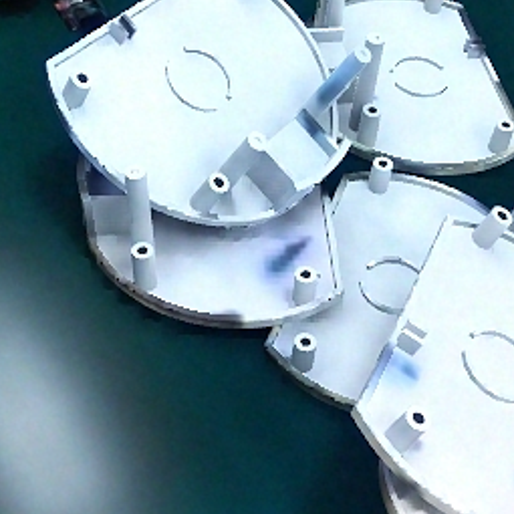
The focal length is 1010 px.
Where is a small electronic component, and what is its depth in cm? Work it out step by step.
Pixel: (71, 7)
Endpoints: (60, 16), (104, 5)
Apparent size = sqrt((104 - 60)^2 + (16 - 5)^2) = 45 px
Physical size: about 1.5 cm
Depth = focal length * physical size / apparent size = 1010 * 1.5 / 45 = 33.7 cm
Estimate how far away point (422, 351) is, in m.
0.218
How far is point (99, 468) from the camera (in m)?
0.234
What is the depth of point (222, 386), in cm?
25.1
